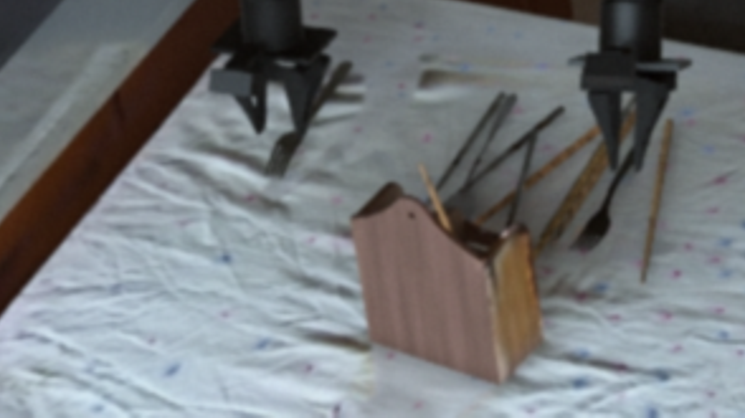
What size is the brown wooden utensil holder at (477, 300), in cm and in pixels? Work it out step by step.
Real size: about 17.3 cm
Opposite edges: (354, 254), (539, 313)
Size in pixels = sqrt((539 - 354)^2 + (313 - 254)^2) = 194 px
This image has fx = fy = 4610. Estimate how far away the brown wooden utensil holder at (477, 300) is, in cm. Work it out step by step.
Distance from the camera = focal length * real size / size in pixels = 4610 * 17.3 / 194 = 411.1 cm
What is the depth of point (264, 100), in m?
4.387
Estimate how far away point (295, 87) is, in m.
4.316
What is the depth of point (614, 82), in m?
4.076
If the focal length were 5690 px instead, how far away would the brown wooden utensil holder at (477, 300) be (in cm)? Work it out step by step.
Distance from the camera = focal length * real size / size in pixels = 5690 * 17.3 / 194 = 507.4 cm
